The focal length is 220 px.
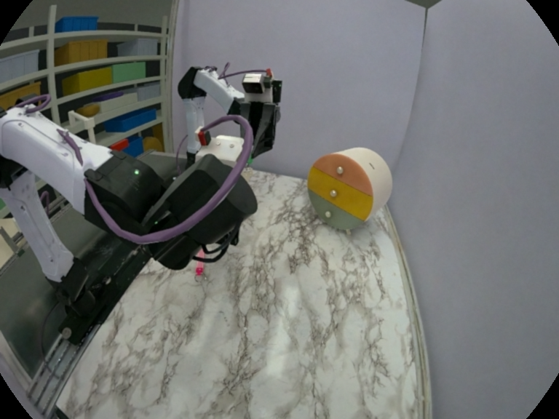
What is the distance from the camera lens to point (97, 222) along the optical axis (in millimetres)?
175

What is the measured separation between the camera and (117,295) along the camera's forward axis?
16.35 inches

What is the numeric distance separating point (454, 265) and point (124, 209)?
0.60 meters

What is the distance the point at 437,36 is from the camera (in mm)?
506

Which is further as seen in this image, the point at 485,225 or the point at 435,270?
the point at 435,270

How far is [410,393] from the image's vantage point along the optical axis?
291 mm

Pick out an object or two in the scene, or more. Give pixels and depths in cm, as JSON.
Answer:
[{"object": "cylinder", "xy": [343, 180], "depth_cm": 61.9}]

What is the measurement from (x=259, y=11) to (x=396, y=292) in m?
1.17

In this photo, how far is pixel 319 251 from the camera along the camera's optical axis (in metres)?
0.64

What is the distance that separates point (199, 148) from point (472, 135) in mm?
826

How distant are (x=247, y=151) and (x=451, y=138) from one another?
62.6cm

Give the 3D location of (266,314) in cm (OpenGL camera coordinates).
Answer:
(-2.8, -23.1, -45.4)

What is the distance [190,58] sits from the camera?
2.797 ft

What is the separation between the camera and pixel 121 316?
0.38m

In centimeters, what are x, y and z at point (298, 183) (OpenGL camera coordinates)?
(8.4, 11.3, -96.8)

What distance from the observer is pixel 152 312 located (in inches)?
16.08

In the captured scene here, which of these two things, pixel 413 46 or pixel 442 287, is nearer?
pixel 442 287

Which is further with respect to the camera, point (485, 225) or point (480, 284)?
point (485, 225)
